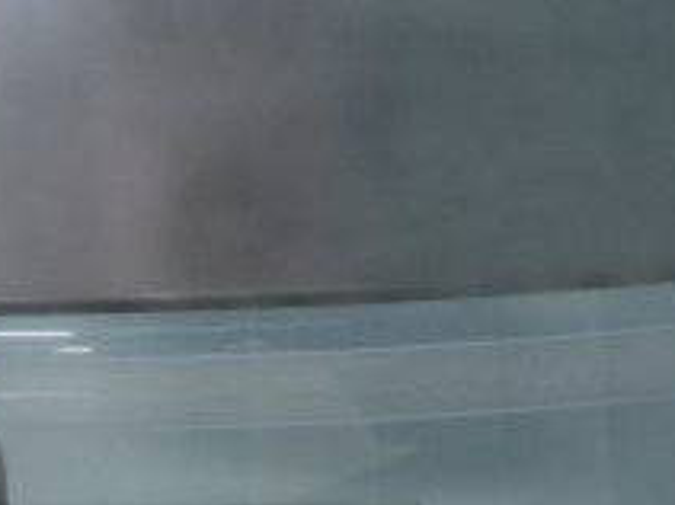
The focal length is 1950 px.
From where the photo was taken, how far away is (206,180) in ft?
0.176

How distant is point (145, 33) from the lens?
2.10 inches

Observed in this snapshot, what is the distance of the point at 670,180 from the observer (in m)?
0.056

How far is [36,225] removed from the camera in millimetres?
54

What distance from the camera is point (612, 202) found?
0.055m

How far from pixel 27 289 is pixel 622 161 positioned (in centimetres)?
1.7

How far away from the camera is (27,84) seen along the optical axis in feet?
0.177

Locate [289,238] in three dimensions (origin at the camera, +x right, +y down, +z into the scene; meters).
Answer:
(-0.001, 0.000, 0.054)

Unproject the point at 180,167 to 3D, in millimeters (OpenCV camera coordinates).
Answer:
(-4, -2, 54)

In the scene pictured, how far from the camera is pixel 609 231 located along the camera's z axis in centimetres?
5.5

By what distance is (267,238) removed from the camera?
54mm

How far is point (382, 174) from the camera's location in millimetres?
54

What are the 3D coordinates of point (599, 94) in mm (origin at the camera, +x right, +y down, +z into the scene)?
(7, -4, 55)
